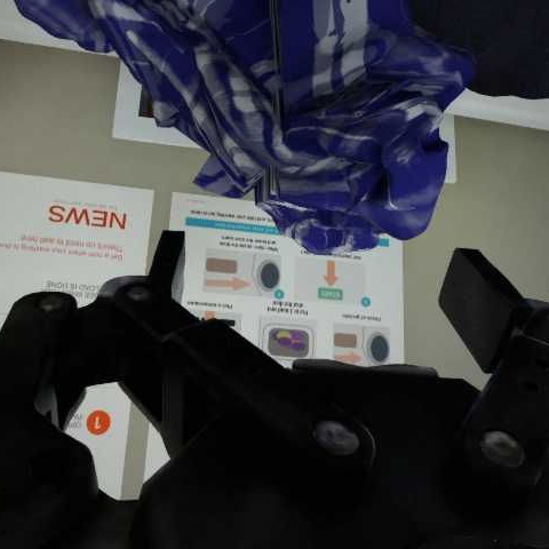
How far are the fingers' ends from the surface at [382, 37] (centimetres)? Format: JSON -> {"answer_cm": 17}
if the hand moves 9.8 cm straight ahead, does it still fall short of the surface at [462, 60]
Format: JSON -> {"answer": true}
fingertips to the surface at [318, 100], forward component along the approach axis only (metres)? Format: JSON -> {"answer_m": 0.15}
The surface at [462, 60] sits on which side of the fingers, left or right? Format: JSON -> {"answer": "right"}
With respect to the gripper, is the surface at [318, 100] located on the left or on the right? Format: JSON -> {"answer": "right"}
